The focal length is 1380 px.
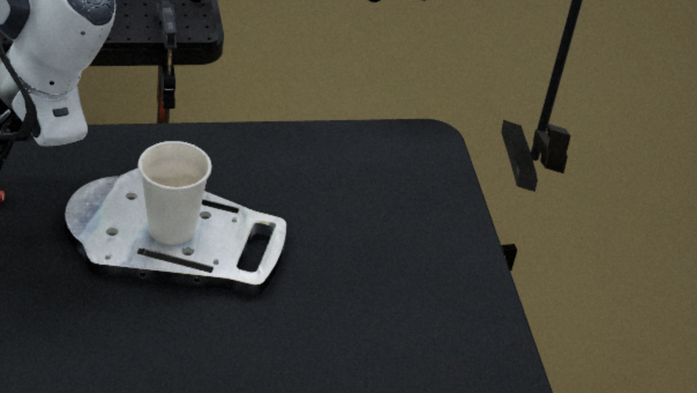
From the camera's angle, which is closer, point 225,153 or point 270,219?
point 270,219

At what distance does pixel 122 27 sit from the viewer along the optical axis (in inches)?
81.71

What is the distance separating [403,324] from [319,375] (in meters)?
0.138

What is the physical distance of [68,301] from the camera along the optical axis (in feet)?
5.471

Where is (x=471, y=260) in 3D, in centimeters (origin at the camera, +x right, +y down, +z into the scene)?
(16.0, 8.3, 180.2)

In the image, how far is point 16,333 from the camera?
162.1cm

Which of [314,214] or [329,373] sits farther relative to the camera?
[314,214]

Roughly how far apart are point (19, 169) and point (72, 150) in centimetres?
7.9

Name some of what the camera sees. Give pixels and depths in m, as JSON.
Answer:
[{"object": "white cup", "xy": [175, 185], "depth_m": 1.747}, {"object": "metal plate", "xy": [109, 220], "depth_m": 1.750}]

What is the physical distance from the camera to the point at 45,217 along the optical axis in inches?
69.61

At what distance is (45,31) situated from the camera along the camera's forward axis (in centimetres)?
154.6

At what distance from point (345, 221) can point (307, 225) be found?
0.172ft

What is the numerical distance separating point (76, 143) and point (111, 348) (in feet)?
1.221

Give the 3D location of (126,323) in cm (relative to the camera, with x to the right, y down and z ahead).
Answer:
(-26.6, 15.2, 165.3)

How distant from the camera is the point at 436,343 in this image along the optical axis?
168.7 cm

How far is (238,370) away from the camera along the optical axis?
161.9 cm

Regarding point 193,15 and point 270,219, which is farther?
point 193,15

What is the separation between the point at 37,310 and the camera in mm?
1651
